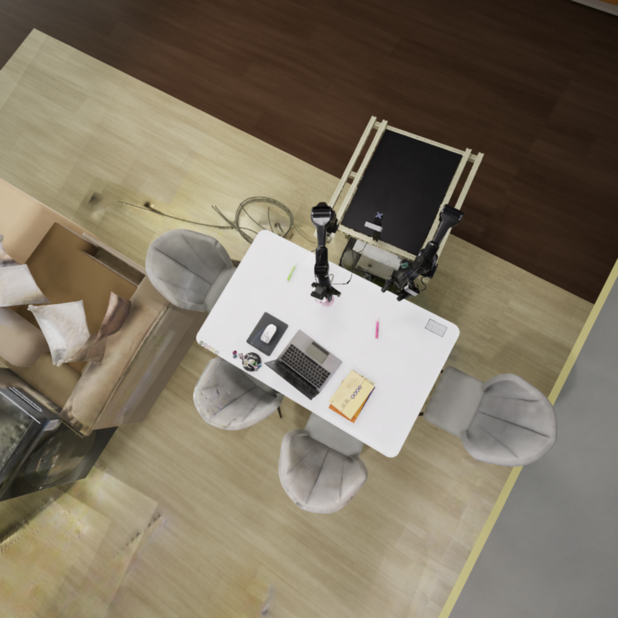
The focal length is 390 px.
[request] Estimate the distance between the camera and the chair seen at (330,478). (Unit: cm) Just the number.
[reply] 200
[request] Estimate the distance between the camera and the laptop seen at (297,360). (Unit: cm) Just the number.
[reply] 209
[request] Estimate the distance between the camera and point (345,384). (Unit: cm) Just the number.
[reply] 198
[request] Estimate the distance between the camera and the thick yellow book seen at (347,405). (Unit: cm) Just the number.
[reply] 196
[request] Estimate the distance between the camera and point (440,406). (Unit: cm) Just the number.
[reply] 223
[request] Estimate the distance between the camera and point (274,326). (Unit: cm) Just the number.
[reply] 213
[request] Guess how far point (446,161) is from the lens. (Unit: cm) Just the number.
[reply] 227
